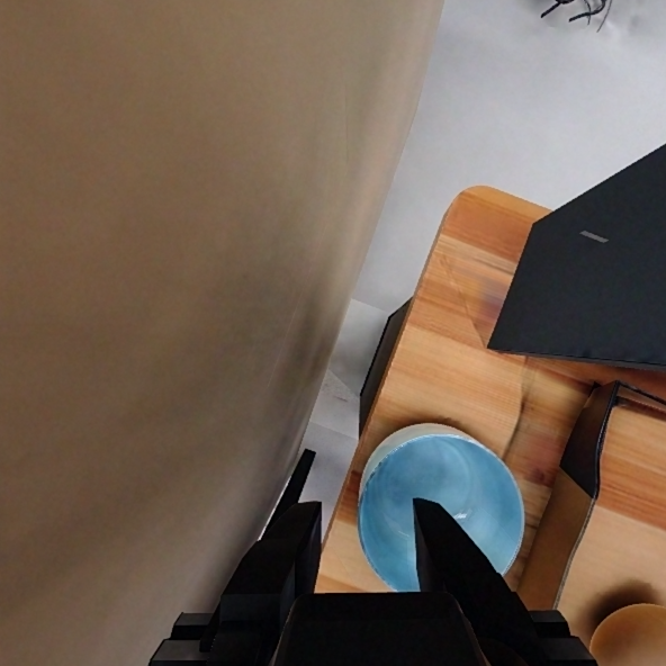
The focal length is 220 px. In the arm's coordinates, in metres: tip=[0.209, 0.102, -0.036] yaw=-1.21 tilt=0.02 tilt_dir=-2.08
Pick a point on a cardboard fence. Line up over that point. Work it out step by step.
Cardboard fence: pixel (545, 586)
Spot straight below the gripper: (364, 495)
Gap right in the picture ≈ 0.089 m
Gap up in the picture ≈ -0.043 m
Picture right, in the arm's axes = (cos(yaw), sin(yaw)) = (cos(-1.21), sin(-1.21)) = (0.353, -0.936)
Picture up, in the arm's axes = (-sin(yaw), cos(yaw)) = (0.936, 0.353)
Move = gap right × picture right + gap up × picture up = 0.089 × (0.353, -0.936) + (-0.043) × (0.936, 0.353) = (-0.009, -0.098) m
Goal = tip + move = (0.209, 0.102) + (-0.009, -0.098) = (0.200, 0.004) m
Length of the move = √((-0.009)² + (-0.098)²) = 0.098 m
Lined up before moving (within 0.02 m)? 0.098 ≥ 0.02, so no
